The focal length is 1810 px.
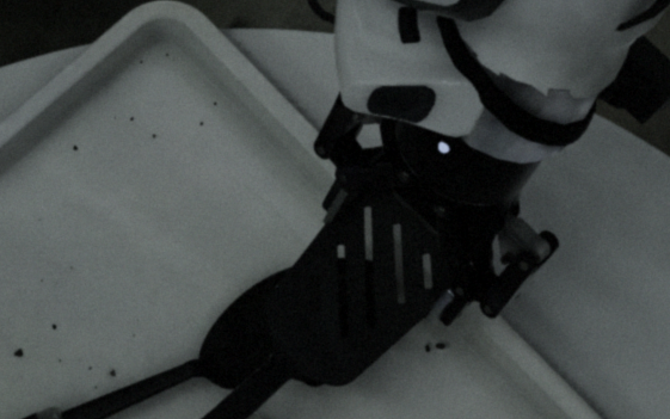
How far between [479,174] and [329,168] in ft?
0.748

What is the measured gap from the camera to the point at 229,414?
98.8 cm

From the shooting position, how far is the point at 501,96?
0.814 meters

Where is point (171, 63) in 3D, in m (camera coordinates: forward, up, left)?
(1.135, 0.091, 0.103)

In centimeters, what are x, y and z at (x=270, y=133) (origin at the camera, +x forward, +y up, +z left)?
(111.4, 4.7, 4.0)

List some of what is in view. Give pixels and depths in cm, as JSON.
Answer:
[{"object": "black slotted utensil", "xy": [306, 336], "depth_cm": 101.1}]

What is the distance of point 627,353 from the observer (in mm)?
1087

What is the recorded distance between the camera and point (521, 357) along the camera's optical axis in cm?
105.5

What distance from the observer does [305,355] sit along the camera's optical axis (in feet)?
3.316

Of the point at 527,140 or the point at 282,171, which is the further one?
the point at 282,171

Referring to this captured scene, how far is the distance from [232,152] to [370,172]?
18.8 cm

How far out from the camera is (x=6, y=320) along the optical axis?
1088 mm

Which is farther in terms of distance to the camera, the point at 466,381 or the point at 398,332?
the point at 466,381

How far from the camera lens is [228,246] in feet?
3.610

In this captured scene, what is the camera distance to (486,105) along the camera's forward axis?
2.692 feet

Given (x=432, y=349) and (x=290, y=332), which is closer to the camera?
(x=290, y=332)

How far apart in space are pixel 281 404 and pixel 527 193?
0.201 meters

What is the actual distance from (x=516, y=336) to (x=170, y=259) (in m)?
0.215
